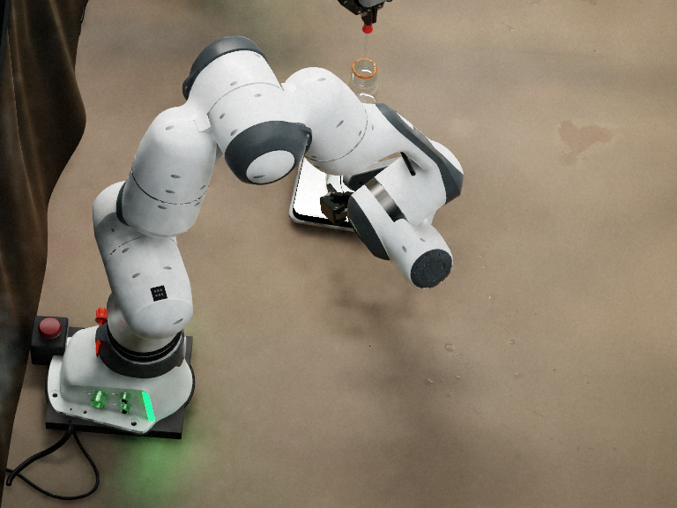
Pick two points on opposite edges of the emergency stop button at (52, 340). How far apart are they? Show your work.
Actual size: about 5.6 cm
Edge pixels: (30, 339), (66, 341)
Apparent size = sqrt((66 - 30)^2 + (341 - 339)^2) = 36 px
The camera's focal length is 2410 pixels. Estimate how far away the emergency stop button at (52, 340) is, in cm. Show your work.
Depth = focal length * actual size / apparent size = 2410 * 5.6 / 36 = 374.9 cm
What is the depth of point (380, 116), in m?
3.406
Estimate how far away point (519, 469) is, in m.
3.720
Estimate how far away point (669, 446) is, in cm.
375.5
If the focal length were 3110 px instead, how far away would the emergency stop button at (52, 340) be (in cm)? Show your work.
Depth = focal length * actual size / apparent size = 3110 * 5.6 / 36 = 483.8 cm
